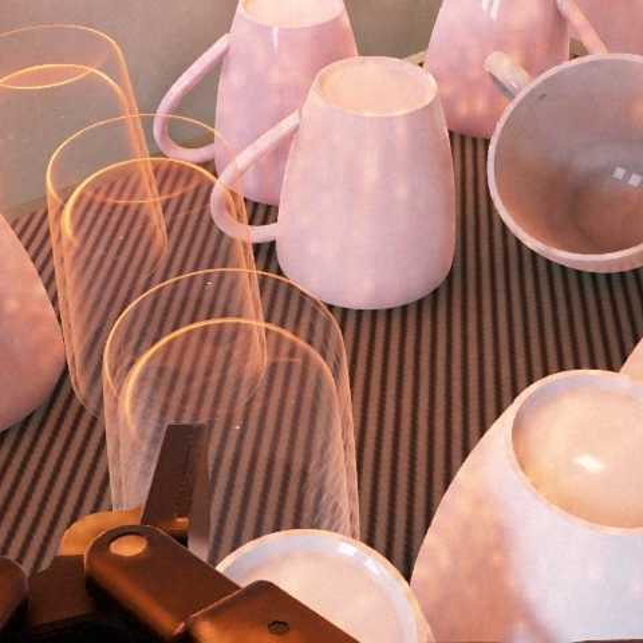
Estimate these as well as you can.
Along the tool axis, the spot at pixel x=560, y=115 sits beyond the tool tip by 204 millimetres.
For the fingertips to be even with the spot at pixel x=528, y=521, the arm must advance 18 millimetres.
Seen from the hand camera, aiming at the spot at pixel x=560, y=115 calls for a shift up.
To point right at the spot at pixel x=528, y=521, I need to shift 28 millimetres right and 31 millimetres down.
With respect to the fingers, the spot at pixel x=560, y=115 is located on the right.
